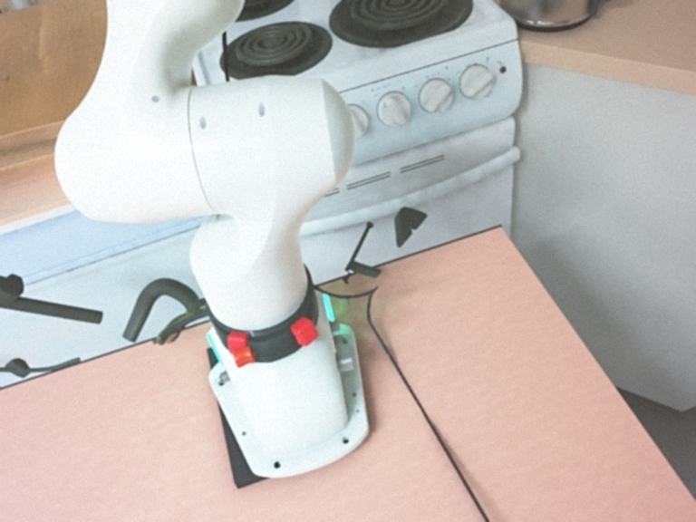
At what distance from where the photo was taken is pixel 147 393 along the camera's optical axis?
815 mm

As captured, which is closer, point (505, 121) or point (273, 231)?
point (273, 231)

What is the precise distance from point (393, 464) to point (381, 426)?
4.8cm

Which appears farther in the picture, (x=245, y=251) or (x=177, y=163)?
(x=245, y=251)

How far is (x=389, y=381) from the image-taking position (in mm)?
789

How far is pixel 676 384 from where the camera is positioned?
1485mm

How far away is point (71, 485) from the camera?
0.745 meters

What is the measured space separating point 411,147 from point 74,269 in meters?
0.612

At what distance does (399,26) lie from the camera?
1047 mm

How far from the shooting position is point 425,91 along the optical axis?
3.354ft

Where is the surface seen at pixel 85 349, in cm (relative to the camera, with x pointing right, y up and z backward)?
(-49.8, -16.8, -121.7)

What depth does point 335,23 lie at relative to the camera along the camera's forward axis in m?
1.117

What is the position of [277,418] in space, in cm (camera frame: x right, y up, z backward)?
(-7.4, -16.7, -67.9)

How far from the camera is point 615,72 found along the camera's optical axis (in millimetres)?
1012

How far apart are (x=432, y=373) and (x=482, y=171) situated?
494mm

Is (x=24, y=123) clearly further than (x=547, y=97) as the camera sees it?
No

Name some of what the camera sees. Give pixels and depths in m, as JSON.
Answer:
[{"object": "dark curved bar", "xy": [180, 291], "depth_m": 0.834}, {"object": "stove knob", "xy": [476, 88], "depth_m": 1.029}]

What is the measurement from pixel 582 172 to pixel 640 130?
143 mm
